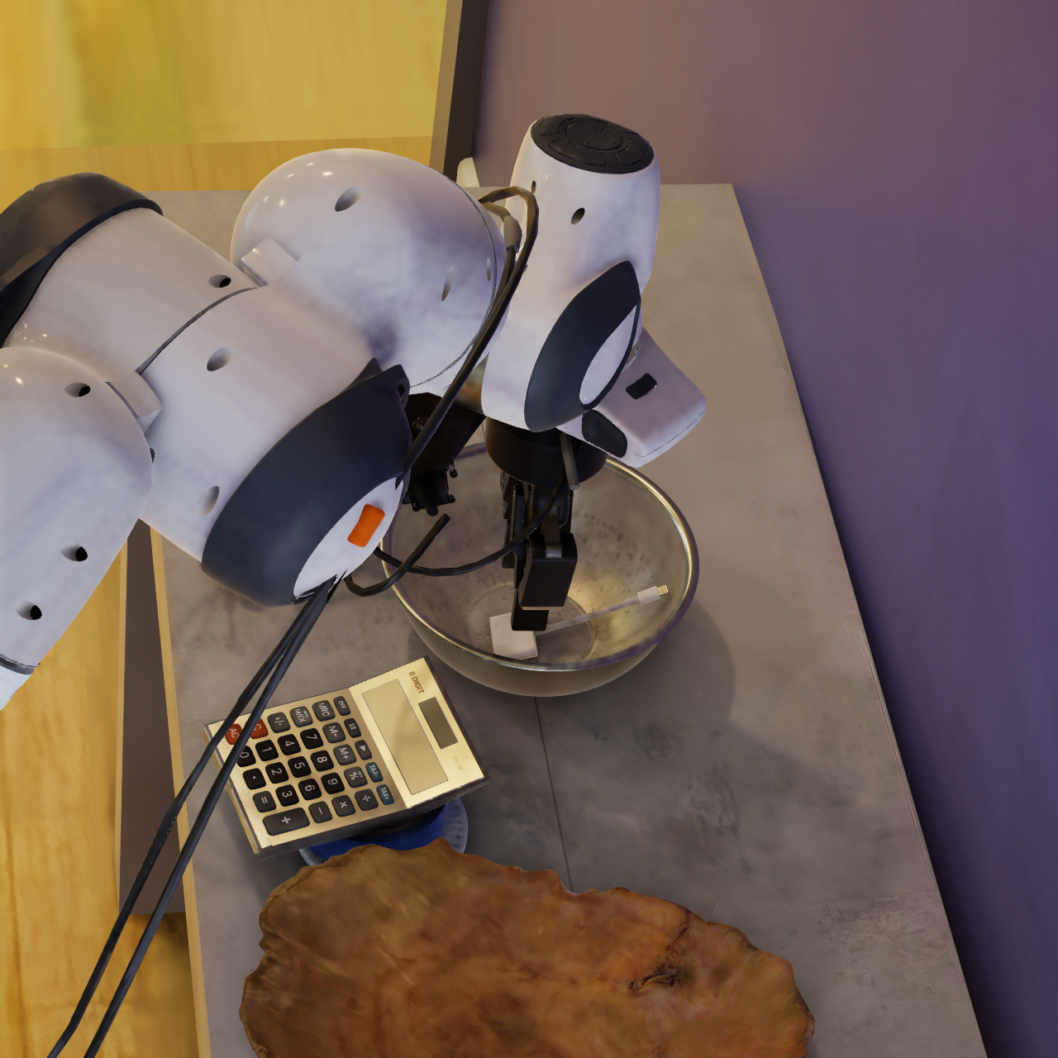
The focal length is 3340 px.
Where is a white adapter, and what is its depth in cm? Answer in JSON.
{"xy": [502, 636], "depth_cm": 209.3}
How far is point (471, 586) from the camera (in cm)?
213.1
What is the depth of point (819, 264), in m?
2.23
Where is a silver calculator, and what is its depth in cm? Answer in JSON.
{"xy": [372, 741], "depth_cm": 197.6}
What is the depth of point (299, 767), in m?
1.96
